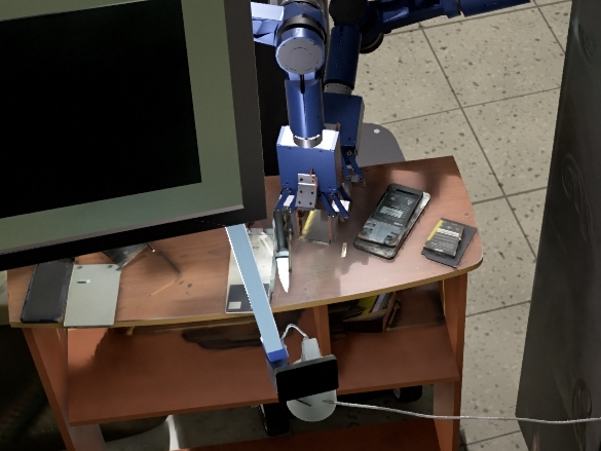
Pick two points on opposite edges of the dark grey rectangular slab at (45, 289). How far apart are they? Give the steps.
Actual size: about 6.2 cm
Opposite edges: (28, 286), (67, 294)
Size in the image = sqrt((67 - 28)^2 + (294 - 286)^2) = 40 px
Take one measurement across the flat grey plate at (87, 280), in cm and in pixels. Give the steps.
Actual size: about 7.5 cm
Opposite edges: (68, 292), (116, 299)
Size in the image = sqrt((116 - 68)^2 + (299 - 292)^2) = 49 px
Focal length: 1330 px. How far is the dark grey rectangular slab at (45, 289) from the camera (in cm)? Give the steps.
Depth = focal length * actual size / size in the image = 1330 * 6.2 / 40 = 206.2 cm
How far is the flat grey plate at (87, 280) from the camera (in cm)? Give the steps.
Depth = focal length * actual size / size in the image = 1330 * 7.5 / 49 = 203.6 cm
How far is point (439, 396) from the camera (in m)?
2.593
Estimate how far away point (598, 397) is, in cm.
222.8
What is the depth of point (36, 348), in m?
2.037
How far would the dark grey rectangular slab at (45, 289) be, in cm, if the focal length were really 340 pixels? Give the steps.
Depth = focal length * actual size / size in the image = 340 * 6.2 / 40 = 52.7 cm
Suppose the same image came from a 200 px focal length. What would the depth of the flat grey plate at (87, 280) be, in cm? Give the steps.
Depth = focal length * actual size / size in the image = 200 * 7.5 / 49 = 30.6 cm
